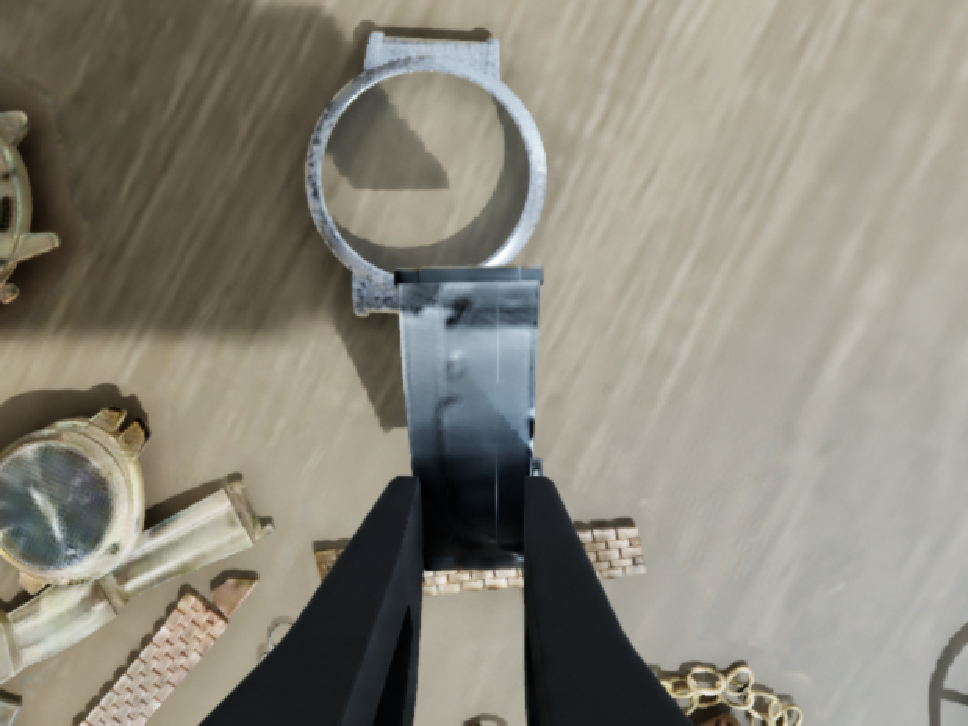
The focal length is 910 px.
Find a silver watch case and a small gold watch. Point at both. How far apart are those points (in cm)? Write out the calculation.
Silver watch case: at (383, 196), depth ≈ 18.0 cm
Small gold watch: at (58, 518), depth ≈ 17.8 cm
Gap across the image ≈ 8.9 cm
Depth gap = 18.0 - 17.8 = 0.2 cm
Distance = sqrt(gap across the image^2 + depth gap^2) = sqrt(8.9^2 + 0.2^2) = 8.9 cm
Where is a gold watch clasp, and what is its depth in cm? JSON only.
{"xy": [218, 535], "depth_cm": 18.5}
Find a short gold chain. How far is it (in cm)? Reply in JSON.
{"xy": [721, 684], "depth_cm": 18.6}
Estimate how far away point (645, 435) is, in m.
0.189
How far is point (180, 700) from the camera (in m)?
0.189
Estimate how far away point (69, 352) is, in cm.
18.9
